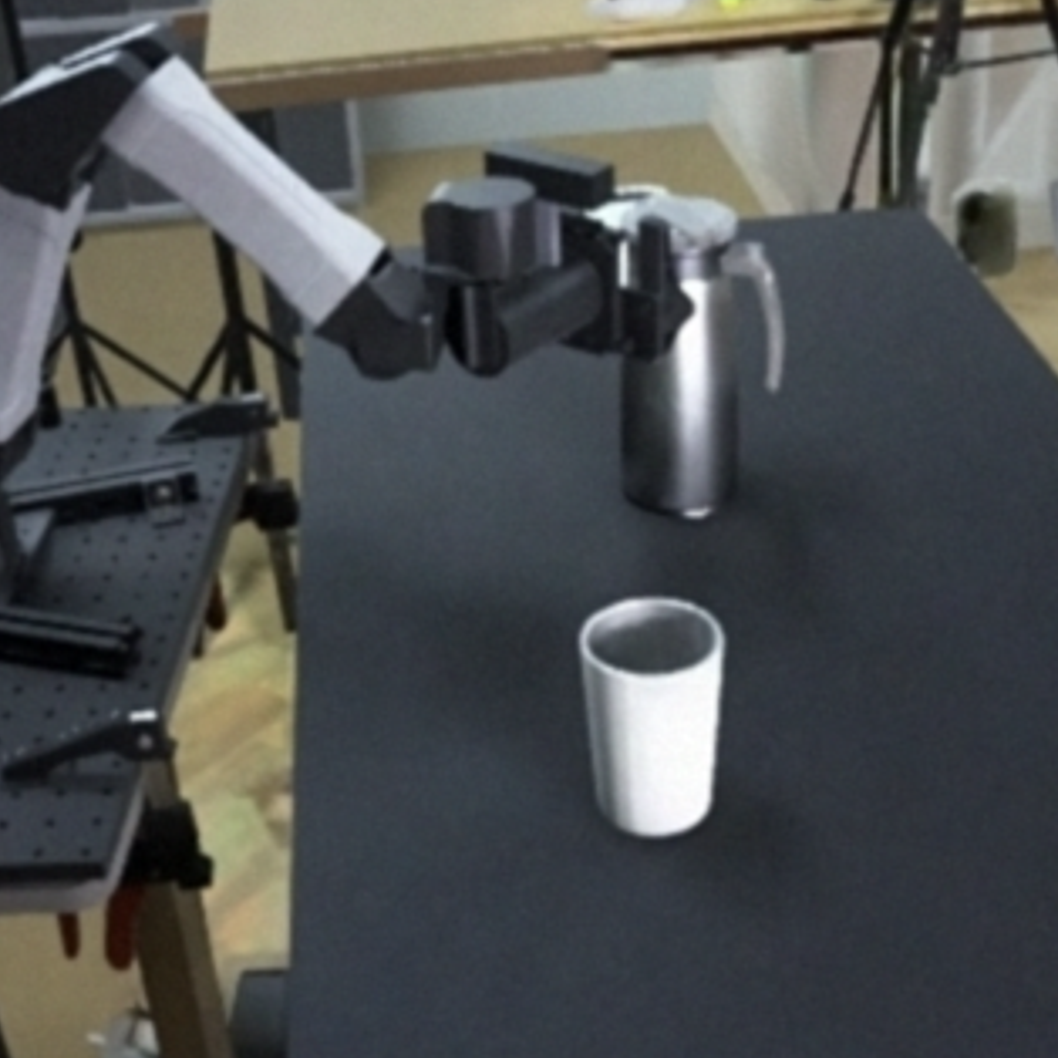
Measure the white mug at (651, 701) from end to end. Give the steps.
Actual size ≈ 14.4 cm
Edge pixels: (651, 600), (651, 835)
Apparent size = 835 − 600 = 235 px
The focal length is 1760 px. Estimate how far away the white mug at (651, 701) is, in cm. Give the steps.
Depth = focal length × actual size ÷ apparent size = 1760 × 14.4 ÷ 235 = 107.8 cm
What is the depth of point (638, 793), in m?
1.06
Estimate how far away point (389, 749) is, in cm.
116.7
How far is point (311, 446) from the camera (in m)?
1.54
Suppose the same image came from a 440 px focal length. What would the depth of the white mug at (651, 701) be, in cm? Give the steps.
Depth = focal length × actual size ÷ apparent size = 440 × 14.4 ÷ 235 = 27.0 cm
